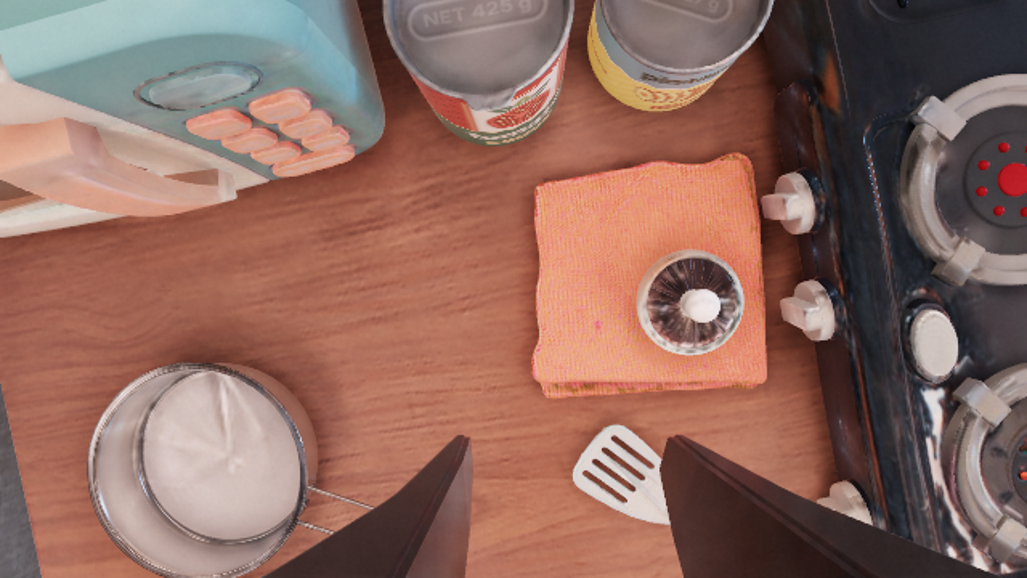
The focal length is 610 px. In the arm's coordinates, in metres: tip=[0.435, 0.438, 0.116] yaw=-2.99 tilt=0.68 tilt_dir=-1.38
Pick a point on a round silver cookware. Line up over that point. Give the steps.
Round silver cookware: at (239, 443)
Spot straight below the gripper: (548, 345)
Offset right in the image ≈ -0.150 m
Offset up in the image ≈ -0.050 m
Image right, in the arm's axes = (cos(yaw), sin(yaw)) = (cos(-2.99), sin(-2.99)) = (-0.989, -0.151)
Image up, in the arm's axes = (-sin(yaw), cos(yaw)) = (0.151, -0.989)
Move = offset right · image right + offset up · image up = -0.150 · (-0.989, -0.151) + (-0.050) · (0.151, -0.989) = (0.141, 0.072) m
New position = tip + move = (0.435, 0.438) + (0.141, 0.072) = (0.576, 0.510) m
Distance to move = √(0.141² + 0.072²) = 0.158 m
Lined up before the move (within 0.02 m)? 0.158 ≥ 0.02, so no
